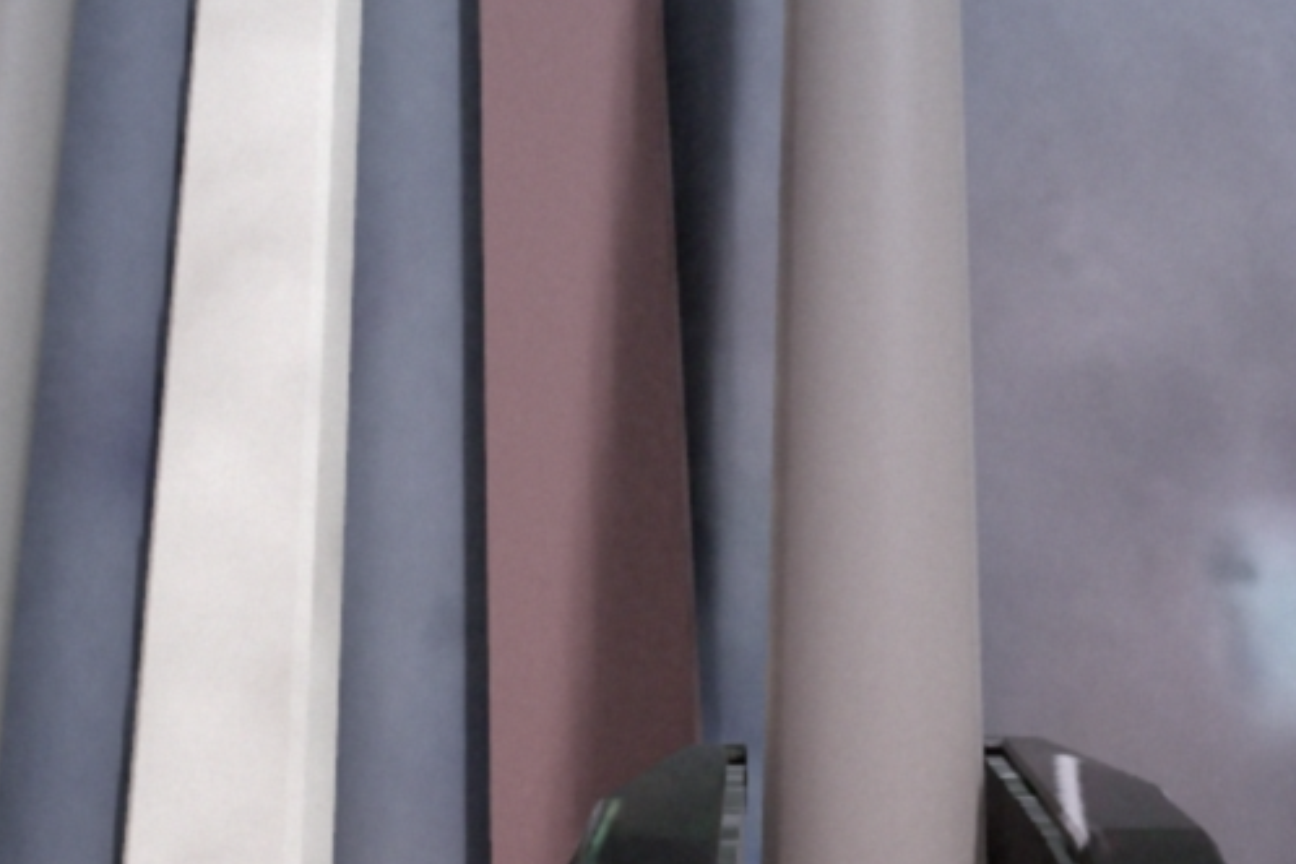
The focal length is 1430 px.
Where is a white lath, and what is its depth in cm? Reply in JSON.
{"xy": [261, 243], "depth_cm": 18.0}
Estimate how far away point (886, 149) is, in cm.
11.4
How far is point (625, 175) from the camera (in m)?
0.18
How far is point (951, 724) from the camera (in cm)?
9.9
